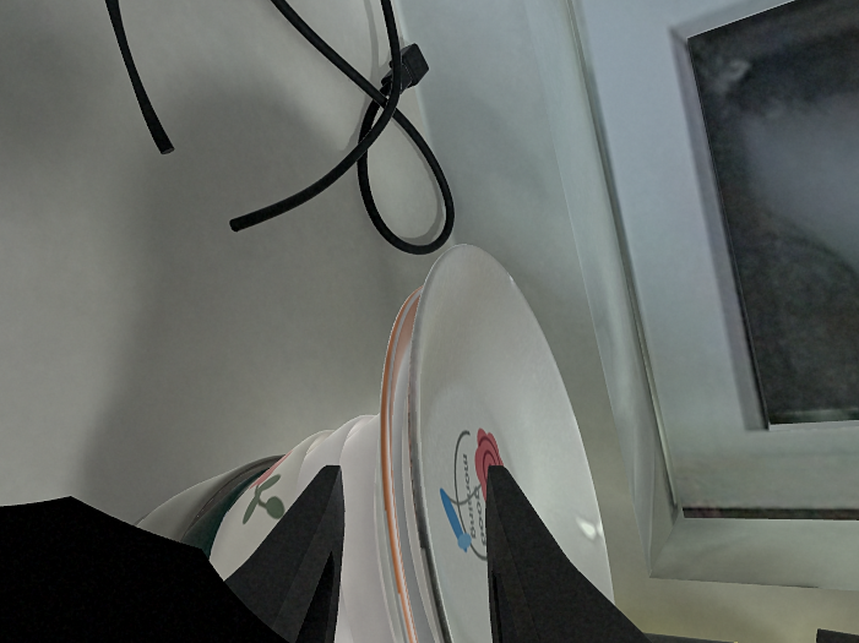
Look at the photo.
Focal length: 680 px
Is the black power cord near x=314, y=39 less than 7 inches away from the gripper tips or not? no
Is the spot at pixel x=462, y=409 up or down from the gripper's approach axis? down
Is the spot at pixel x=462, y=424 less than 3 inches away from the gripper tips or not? no
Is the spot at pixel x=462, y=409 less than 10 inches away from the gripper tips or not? yes
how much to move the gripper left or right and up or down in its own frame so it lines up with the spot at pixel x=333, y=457 left 1.1 inches and down 2.5 inches
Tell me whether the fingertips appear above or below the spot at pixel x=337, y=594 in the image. above
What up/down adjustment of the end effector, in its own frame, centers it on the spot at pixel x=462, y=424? down 3.2 inches
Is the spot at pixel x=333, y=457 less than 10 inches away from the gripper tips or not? yes
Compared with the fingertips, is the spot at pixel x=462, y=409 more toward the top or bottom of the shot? top
